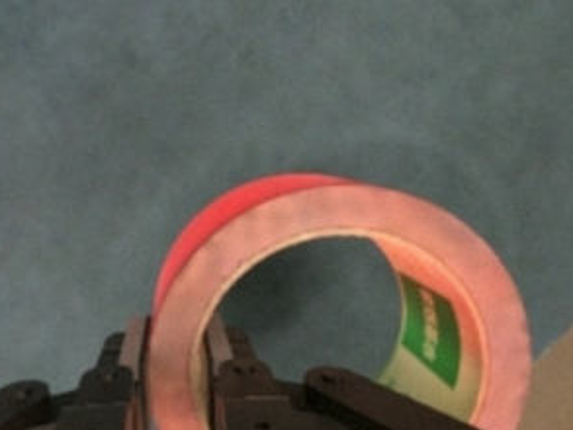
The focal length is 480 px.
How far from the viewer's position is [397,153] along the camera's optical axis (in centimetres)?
22.2

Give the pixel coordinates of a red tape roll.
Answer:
[472,307]

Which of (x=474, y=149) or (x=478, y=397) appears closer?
(x=478, y=397)

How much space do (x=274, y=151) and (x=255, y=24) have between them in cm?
5.3

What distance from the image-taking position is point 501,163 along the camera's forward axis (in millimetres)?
233

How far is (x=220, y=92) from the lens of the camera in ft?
0.66

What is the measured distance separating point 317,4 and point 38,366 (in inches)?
7.76

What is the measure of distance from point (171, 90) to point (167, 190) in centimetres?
4.2

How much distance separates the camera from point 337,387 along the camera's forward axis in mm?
106

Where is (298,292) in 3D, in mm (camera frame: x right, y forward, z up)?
(3, 222, -34)

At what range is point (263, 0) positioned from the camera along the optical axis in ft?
0.65

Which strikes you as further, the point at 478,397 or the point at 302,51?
the point at 302,51

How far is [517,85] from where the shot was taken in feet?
0.75

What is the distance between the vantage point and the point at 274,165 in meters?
0.21

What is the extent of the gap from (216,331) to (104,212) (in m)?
0.09

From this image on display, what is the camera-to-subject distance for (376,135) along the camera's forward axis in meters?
0.22

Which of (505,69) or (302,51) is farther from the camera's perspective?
(505,69)

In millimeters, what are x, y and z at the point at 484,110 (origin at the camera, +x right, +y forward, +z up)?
(78, 227, 44)
